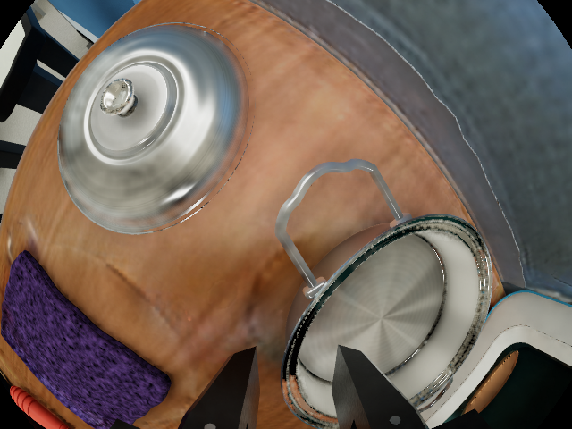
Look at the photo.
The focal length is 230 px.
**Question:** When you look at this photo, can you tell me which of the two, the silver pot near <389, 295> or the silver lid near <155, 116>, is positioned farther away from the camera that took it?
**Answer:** silver pot

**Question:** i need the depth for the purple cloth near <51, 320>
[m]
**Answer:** 0.062

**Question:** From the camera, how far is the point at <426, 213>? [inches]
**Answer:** 3.7

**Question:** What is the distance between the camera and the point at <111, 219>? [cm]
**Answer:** 6.8

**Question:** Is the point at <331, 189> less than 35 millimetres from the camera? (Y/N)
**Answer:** N.

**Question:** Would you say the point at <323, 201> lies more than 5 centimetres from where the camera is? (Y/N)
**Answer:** Y.

